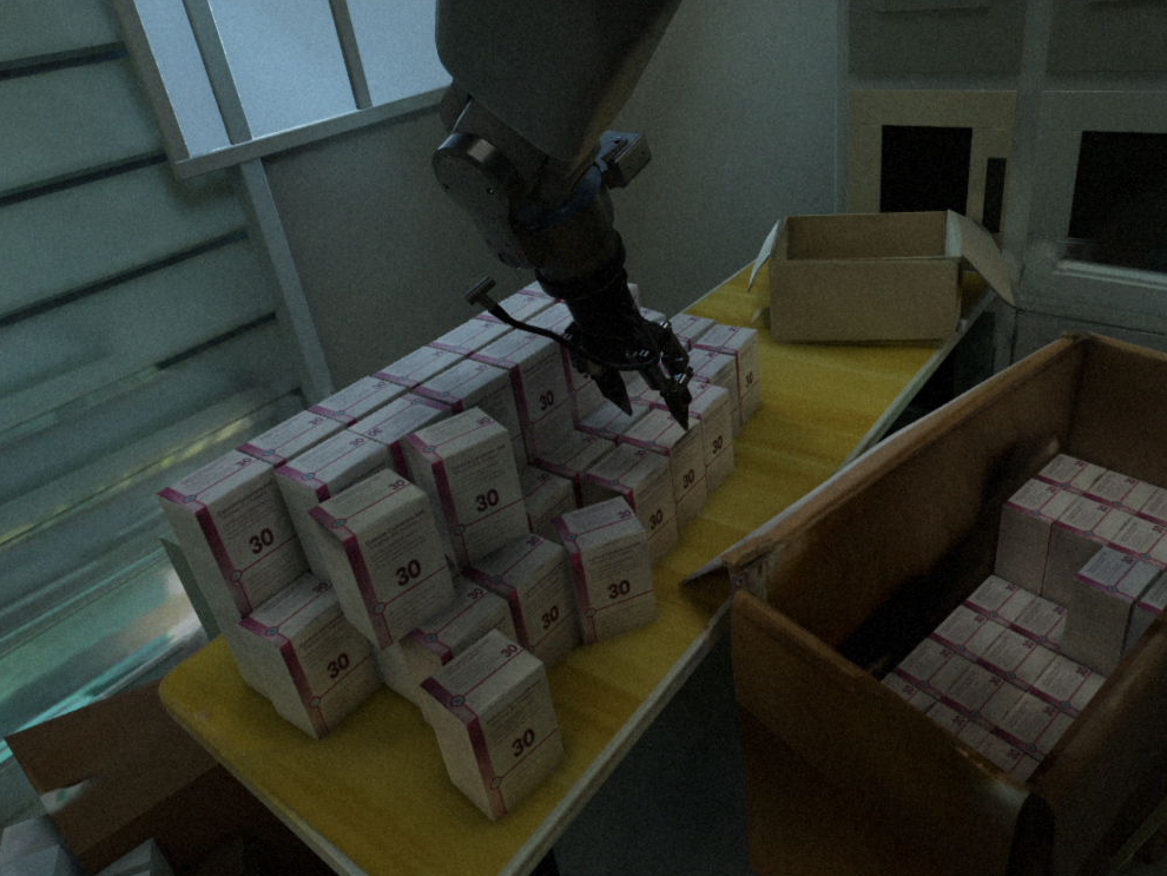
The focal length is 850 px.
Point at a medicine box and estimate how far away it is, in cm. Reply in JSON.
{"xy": [474, 460], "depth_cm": 60.4}
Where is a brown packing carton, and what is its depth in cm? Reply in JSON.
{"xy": [868, 865], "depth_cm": 62.1}
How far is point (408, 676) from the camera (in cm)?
62.5
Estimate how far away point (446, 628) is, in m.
0.58
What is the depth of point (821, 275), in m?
1.07
